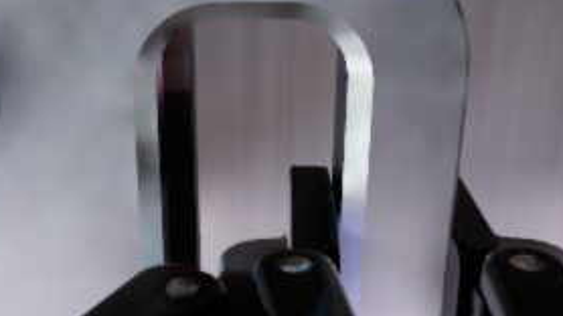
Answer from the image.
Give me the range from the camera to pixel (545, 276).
about 0.126 meters

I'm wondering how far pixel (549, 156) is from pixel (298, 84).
about 0.287 meters

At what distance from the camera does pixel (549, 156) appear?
about 0.977 meters

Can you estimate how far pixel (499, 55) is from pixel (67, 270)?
about 0.837 meters

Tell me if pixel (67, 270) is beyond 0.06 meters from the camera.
yes

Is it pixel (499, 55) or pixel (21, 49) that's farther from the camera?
pixel (499, 55)

